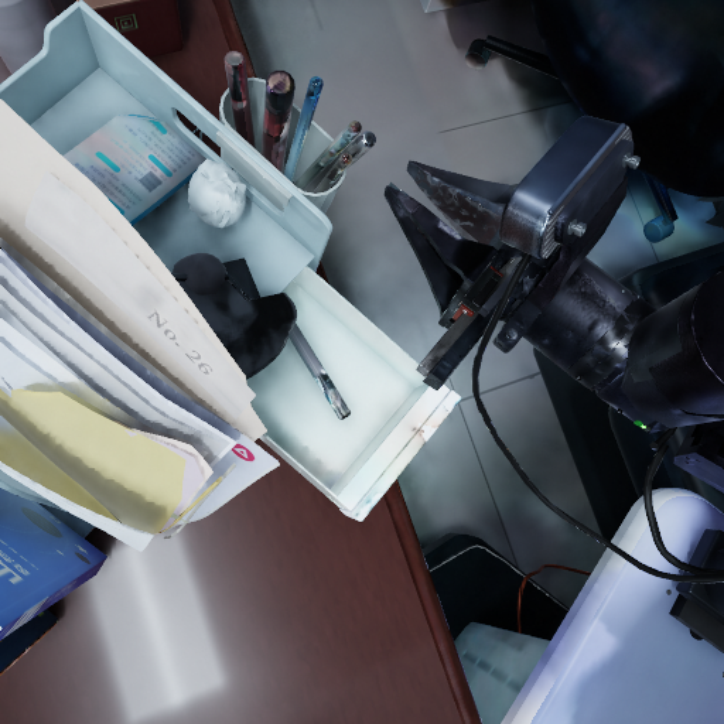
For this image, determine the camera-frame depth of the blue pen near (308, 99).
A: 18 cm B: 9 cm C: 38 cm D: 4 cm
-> C: 38 cm
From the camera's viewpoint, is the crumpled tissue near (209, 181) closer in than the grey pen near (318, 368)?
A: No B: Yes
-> B: Yes
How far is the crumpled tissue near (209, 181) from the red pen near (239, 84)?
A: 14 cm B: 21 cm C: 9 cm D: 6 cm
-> D: 6 cm
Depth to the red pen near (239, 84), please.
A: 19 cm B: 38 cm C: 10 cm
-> B: 38 cm
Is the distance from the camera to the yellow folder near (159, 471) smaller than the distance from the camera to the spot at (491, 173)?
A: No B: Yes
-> B: Yes
